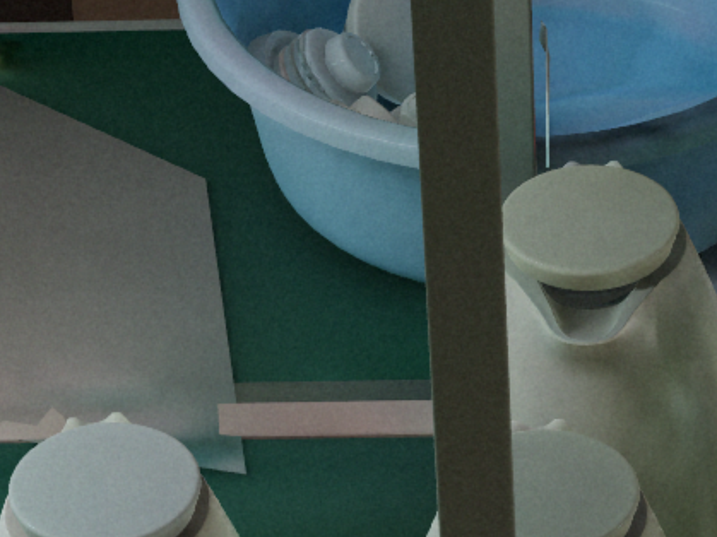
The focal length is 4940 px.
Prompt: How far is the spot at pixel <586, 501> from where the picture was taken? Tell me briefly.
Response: Somewhere near 2.11 m.

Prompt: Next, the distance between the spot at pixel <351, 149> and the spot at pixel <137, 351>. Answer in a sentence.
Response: It comes to 0.17 m.

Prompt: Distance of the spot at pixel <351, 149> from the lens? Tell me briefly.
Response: Roughly 2.47 m.

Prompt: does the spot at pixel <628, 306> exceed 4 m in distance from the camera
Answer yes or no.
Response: no

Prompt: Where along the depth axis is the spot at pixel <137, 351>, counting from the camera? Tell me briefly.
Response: Maybe 2.55 m.

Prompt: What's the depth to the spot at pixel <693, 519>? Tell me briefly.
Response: Estimated at 2.31 m.

